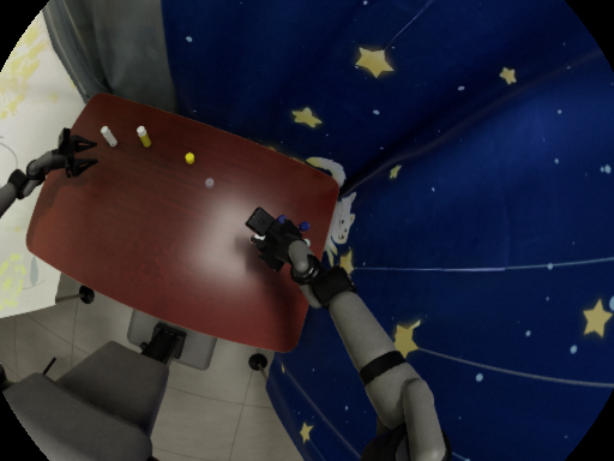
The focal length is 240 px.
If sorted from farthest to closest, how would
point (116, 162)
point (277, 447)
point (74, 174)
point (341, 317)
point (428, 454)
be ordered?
point (277, 447) > point (116, 162) > point (74, 174) > point (341, 317) > point (428, 454)

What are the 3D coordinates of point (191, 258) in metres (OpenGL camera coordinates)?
(-0.320, -0.078, -0.602)

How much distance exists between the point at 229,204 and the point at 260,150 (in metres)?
0.203

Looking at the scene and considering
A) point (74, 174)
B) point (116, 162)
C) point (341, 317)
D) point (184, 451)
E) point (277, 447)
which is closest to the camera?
point (341, 317)

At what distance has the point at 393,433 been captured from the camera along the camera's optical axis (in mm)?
164

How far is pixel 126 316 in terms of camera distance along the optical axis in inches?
41.33

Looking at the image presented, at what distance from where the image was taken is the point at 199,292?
0.597 meters

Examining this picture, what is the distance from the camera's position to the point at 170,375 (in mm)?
1088

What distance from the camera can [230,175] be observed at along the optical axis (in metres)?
0.674

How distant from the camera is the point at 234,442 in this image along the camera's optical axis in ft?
3.699

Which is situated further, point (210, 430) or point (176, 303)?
point (210, 430)

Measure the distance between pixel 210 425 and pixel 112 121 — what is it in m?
1.731

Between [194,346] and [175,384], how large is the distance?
43.6 centimetres

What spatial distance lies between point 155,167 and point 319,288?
1.934ft

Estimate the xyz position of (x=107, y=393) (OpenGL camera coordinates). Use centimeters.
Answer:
(-30.9, -25.2, -21.2)

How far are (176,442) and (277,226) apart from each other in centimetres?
173.0

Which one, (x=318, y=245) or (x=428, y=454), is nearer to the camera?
(x=428, y=454)

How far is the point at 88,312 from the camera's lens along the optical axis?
0.944 m

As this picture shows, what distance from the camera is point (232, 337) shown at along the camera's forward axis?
0.610 meters

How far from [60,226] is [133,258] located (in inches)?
11.72

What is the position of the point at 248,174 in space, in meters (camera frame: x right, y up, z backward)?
(-0.177, 0.169, -0.695)

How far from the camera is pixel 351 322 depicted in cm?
30.5

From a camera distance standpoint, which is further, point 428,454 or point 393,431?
point 393,431
